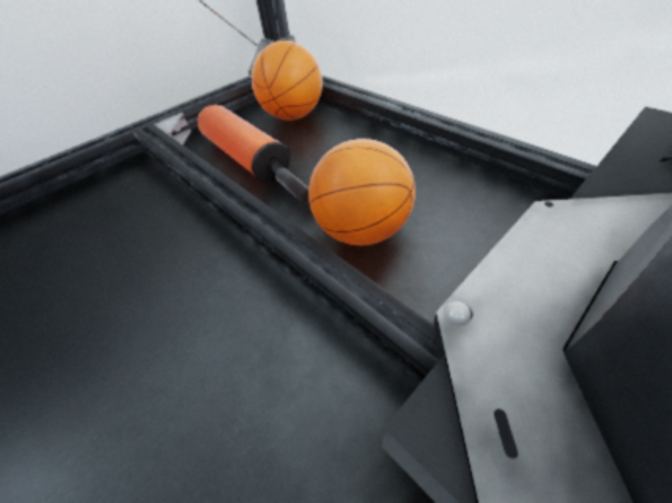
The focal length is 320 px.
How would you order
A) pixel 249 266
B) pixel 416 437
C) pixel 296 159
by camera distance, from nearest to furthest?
pixel 416 437, pixel 249 266, pixel 296 159

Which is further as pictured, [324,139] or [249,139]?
[324,139]

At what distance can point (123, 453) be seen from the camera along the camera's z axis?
0.144 metres

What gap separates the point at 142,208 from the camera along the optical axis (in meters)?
0.259

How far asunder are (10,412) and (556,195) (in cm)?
34.4

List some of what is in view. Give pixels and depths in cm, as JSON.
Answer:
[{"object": "small basketball", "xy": [362, 186], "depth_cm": 16.7}, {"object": "ball pump", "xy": [271, 167], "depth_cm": 25.6}]

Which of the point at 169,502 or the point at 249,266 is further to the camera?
the point at 249,266

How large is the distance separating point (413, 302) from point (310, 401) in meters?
0.075

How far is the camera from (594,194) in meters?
0.161

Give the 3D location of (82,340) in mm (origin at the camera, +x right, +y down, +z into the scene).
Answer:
(-142, 50, 184)

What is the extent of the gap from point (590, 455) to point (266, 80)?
0.316 m

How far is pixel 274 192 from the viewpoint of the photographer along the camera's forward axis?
0.259 m

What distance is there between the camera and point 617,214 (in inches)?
5.76

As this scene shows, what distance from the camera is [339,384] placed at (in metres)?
0.156

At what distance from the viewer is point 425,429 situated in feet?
0.323

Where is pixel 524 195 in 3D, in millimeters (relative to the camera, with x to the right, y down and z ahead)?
(137, -41, 233)

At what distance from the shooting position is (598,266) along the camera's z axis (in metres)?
0.129

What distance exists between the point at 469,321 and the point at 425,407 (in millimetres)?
35
